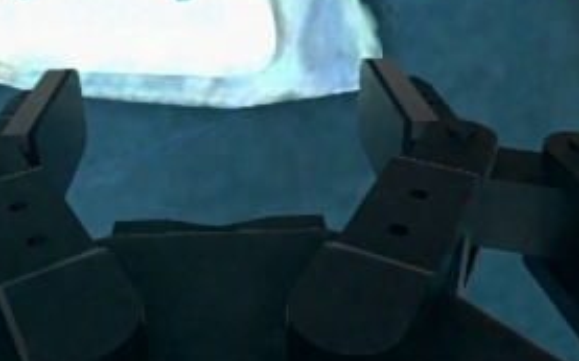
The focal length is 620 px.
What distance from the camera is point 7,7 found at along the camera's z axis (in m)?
0.21

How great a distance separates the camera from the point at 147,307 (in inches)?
2.99

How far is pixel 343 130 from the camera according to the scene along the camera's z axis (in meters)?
0.28

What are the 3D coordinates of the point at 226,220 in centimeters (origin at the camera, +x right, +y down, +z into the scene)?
(-3.0, 1.7, 29.1)

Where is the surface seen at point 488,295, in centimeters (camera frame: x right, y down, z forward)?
(9.2, 5.2, 31.9)

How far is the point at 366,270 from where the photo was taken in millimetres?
70

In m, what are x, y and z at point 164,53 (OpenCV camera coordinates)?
(-0.046, -0.047, 0.220)

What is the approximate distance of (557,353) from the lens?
13.20 inches

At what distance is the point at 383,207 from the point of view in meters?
0.09

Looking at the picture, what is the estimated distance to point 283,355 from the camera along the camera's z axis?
70 mm

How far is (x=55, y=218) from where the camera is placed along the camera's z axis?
0.264 feet

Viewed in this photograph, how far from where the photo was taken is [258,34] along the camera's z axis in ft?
0.73

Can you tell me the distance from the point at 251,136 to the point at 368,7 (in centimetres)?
7.6
